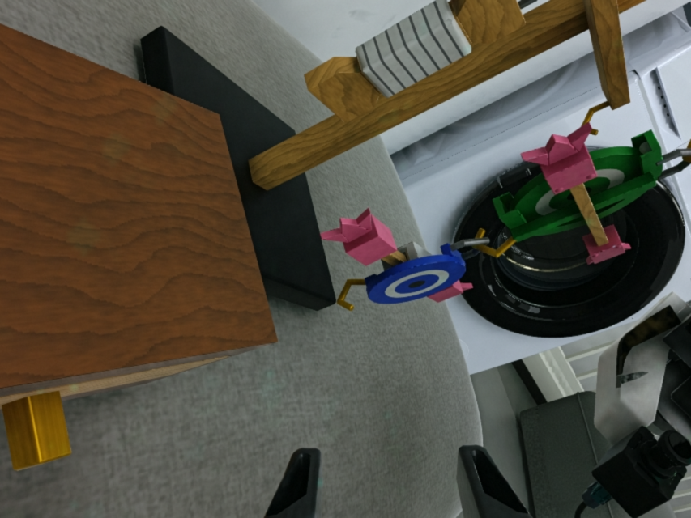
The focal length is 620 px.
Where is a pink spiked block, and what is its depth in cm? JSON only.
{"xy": [369, 235], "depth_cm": 23.5}
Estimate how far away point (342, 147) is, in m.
0.316
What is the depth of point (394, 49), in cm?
22.4
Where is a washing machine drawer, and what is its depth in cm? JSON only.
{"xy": [674, 74], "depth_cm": 112.9}
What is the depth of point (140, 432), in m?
0.226
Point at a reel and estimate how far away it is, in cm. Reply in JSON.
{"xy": [437, 46], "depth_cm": 22.5}
